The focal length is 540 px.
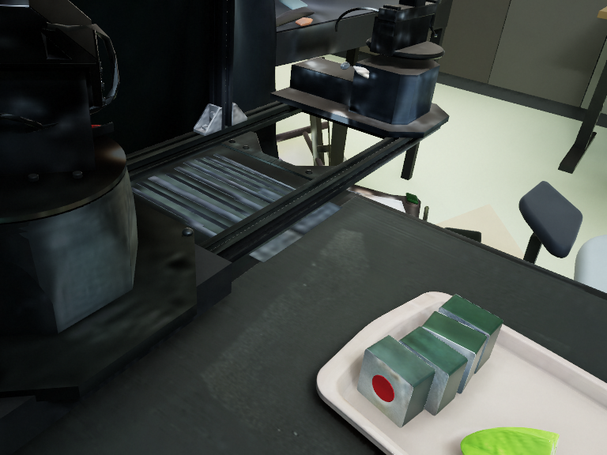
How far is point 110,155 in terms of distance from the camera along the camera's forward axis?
324 mm

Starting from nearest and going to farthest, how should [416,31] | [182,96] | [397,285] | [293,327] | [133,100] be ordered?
1. [293,327]
2. [397,285]
3. [133,100]
4. [182,96]
5. [416,31]

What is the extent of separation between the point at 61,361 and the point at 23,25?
0.165m

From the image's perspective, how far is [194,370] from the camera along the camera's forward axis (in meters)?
0.344

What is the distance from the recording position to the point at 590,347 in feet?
1.311

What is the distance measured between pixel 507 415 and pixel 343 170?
32.1 centimetres

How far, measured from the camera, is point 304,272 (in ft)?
1.462

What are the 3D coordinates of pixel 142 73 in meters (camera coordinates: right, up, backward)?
(-0.174, 0.167, -0.580)

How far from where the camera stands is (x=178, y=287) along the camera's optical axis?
13.42 inches

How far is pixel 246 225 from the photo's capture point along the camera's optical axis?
47.1 centimetres

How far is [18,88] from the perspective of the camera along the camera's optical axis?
0.269 metres

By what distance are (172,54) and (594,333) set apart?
0.493 m

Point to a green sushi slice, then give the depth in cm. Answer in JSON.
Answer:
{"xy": [427, 349], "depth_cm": 32.5}

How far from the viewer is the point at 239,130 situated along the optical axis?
2.218ft

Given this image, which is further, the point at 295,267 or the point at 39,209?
the point at 295,267

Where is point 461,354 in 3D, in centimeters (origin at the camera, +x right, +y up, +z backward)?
(9.6, -7.7, -32.4)

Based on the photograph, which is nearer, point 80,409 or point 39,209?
point 39,209

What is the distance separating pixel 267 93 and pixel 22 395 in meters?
0.612
